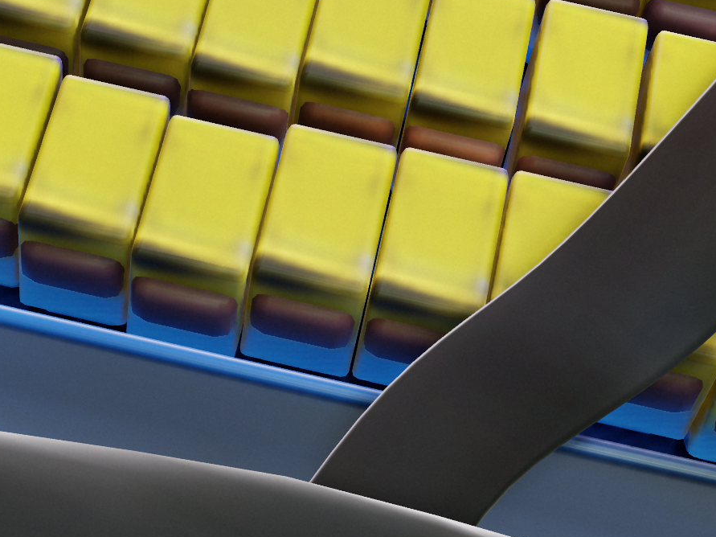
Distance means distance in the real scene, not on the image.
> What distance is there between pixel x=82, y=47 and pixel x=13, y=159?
2.7 cm.
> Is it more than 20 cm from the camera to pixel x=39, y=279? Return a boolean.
True
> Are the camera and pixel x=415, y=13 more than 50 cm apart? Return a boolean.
False
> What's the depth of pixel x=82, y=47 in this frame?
36.4 cm.
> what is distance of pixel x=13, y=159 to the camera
34.6 cm.
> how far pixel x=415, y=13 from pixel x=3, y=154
7.4 cm.
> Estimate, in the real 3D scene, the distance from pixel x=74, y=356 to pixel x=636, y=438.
10.2 cm.
